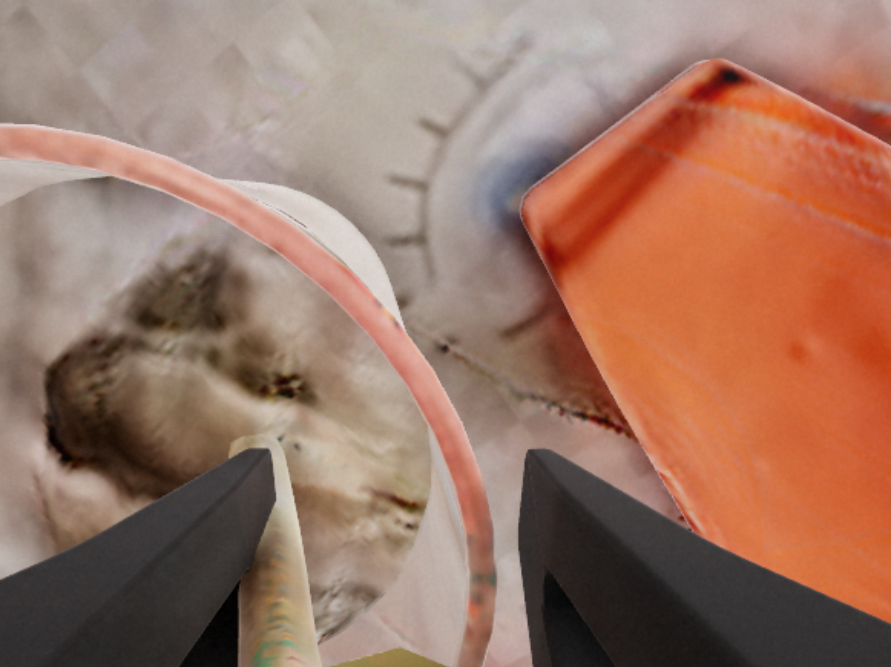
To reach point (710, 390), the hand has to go right.
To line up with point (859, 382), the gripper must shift right.
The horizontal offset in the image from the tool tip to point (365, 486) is five millimetres left.
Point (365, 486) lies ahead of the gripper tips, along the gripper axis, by eighteen millimetres.
